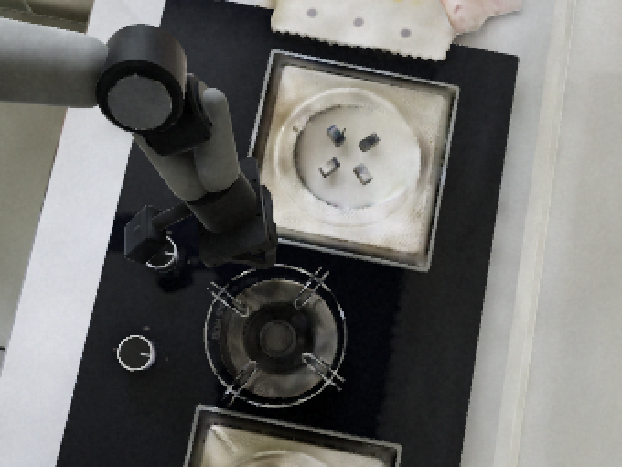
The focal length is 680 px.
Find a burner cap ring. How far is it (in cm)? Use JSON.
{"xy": [278, 321], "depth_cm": 73.8}
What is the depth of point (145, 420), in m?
0.742
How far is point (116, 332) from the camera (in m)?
0.756
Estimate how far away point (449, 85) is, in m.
0.806
